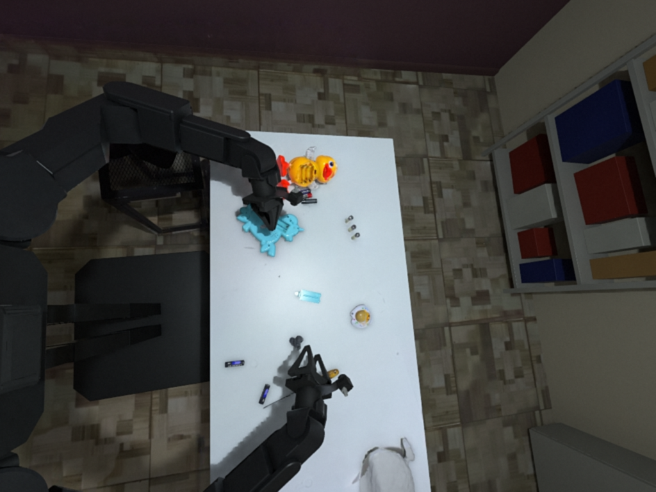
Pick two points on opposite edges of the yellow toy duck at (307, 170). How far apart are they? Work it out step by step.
Physical size ≈ 10.2 cm
Edges: (306, 150), (308, 186)
Size in the image = sqrt((308 - 306)^2 + (186 - 150)^2) = 36 px
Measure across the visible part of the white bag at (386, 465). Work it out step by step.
Physical size ≈ 13.1 cm
Edges: (362, 465), (408, 465)
Size in the image = 408 - 362 = 46 px
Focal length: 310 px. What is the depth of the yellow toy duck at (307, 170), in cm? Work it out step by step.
Distance from the camera = focal length * physical size / size in the image = 310 * 10.2 / 36 = 87.8 cm
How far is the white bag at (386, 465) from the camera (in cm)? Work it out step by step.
Distance from the camera = focal length * physical size / size in the image = 310 * 13.1 / 46 = 88.3 cm
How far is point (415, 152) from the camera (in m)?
2.16
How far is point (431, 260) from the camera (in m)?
2.03
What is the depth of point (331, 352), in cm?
89.0
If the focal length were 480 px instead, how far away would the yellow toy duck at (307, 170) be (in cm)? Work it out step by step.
Distance from the camera = focal length * physical size / size in the image = 480 * 10.2 / 36 = 136.0 cm
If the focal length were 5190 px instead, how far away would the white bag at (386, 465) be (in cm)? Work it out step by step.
Distance from the camera = focal length * physical size / size in the image = 5190 * 13.1 / 46 = 1478.0 cm
